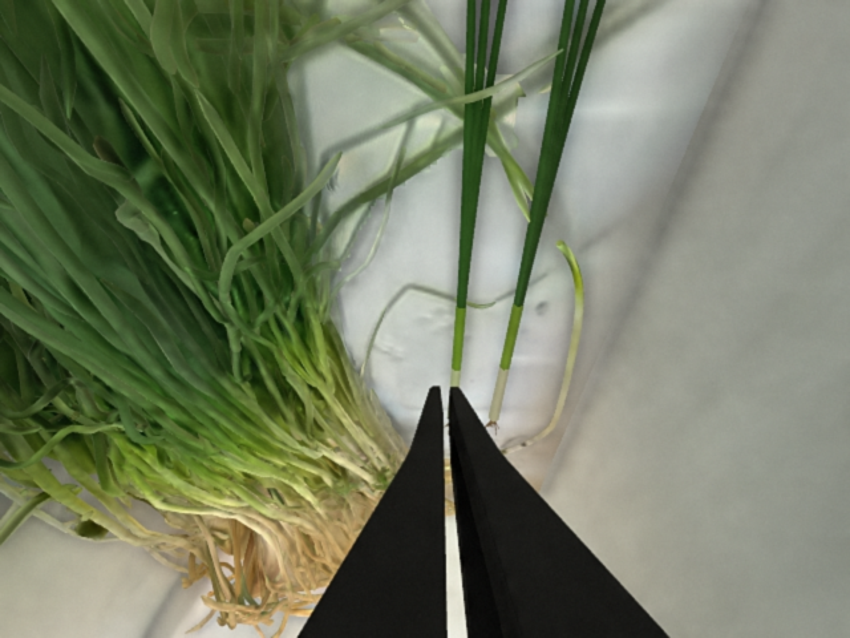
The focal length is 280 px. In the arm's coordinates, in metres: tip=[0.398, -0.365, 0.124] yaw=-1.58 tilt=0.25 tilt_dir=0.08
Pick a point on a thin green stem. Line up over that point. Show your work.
Thin green stem: at (573, 344)
Going straight down, the gripper lands at: (438, 319)
Offset right in the image ≈ 0.086 m
Offset up in the image ≈ -0.015 m
Image right, in the arm's axes = (cos(yaw), sin(yaw)) = (cos(-1.58), sin(-1.58)) = (-0.009, -1.000)
Image up, in the arm's axes = (-sin(yaw), cos(yaw)) = (1.000, -0.009)
Move = offset right × image right + offset up × image up = 0.086 × (-0.009, -1.000) + (-0.015) × (1.000, -0.009) = (-0.016, -0.086) m
Target = tip + move = (0.398, -0.365) + (-0.016, -0.086) = (0.382, -0.451) m
Distance to move = √((-0.016)² + (-0.086)²) = 0.087 m
Lined up to begin with (within 0.02 m)? 0.087 ≥ 0.02, so no
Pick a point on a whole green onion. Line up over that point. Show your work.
Whole green onion: at (480, 117)
Going straight down, the gripper lands at: (438, 319)
Offset right in the image ≈ 0.015 m
Offset up in the image ≈ 0.099 m
Image right, in the arm's axes = (cos(yaw), sin(yaw)) = (cos(-1.58), sin(-1.58)) = (-0.009, -1.000)
Image up, in the arm's axes = (-sin(yaw), cos(yaw)) = (1.000, -0.009)
Move = offset right × image right + offset up × image up = 0.015 × (-0.009, -1.000) + 0.099 × (1.000, -0.009) = (0.099, -0.016) m
Target = tip + move = (0.398, -0.365) + (0.099, -0.016) = (0.497, -0.381) m
Distance to move = √(0.099² + (-0.016)²) = 0.100 m
Lined up to begin with (within 0.02 m)? 0.100 ≥ 0.02, so no
